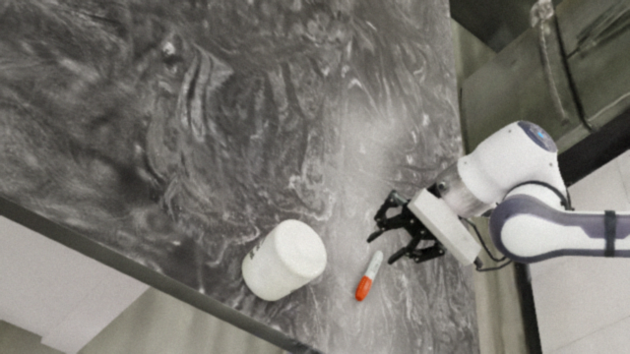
between the white mug @ (298, 250) and the marker @ (373, 265) which is further from camera
Answer:
The marker
Which sits closer to the camera, the point at (324, 295) or the point at (412, 141), in this frame?
Answer:
The point at (324, 295)
How far off is the marker @ (373, 265) from the point at (537, 136)? Give it in m.
Answer:
0.41 m
